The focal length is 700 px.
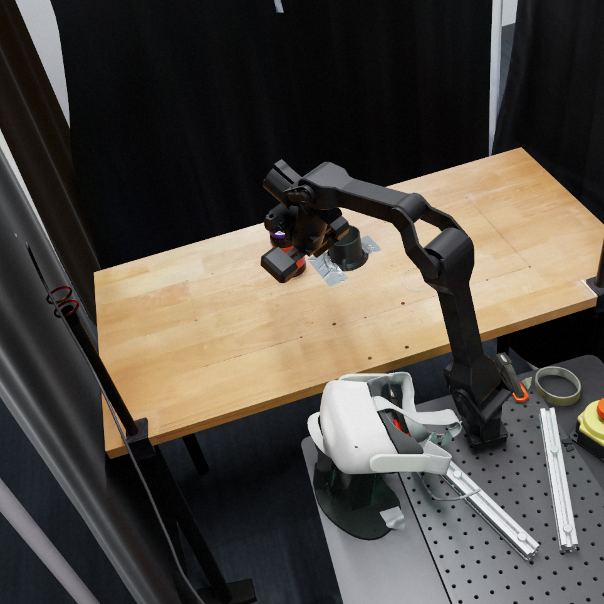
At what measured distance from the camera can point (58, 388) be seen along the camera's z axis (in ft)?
4.481

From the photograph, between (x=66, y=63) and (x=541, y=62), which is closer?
(x=66, y=63)

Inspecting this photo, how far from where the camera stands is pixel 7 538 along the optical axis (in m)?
2.287

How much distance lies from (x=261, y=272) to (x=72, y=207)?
2.722 feet

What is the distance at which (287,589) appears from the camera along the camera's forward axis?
6.603 ft

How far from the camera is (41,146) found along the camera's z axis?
212.8 centimetres

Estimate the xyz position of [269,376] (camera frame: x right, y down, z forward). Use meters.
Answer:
(-0.068, 0.154, 1.458)

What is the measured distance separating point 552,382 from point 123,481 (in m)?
0.995

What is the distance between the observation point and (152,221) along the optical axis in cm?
208.3

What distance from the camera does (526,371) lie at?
8.032ft

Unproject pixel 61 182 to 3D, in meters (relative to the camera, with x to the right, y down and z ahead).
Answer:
(-0.735, -0.365, 2.151)

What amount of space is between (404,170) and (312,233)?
40.98 inches

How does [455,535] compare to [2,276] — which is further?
[2,276]

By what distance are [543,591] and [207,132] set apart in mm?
1401

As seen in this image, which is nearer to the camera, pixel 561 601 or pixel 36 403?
pixel 561 601

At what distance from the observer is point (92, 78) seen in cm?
168.5

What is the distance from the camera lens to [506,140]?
2.004 metres
